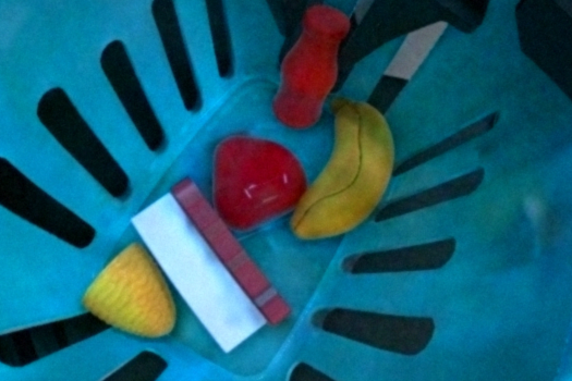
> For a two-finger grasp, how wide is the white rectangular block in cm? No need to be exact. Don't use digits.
two centimetres
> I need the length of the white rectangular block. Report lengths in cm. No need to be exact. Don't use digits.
seven centimetres
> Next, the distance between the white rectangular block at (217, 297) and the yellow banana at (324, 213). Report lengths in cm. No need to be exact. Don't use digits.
six centimetres
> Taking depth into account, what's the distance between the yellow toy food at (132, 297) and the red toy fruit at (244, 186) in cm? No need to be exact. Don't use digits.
seven centimetres
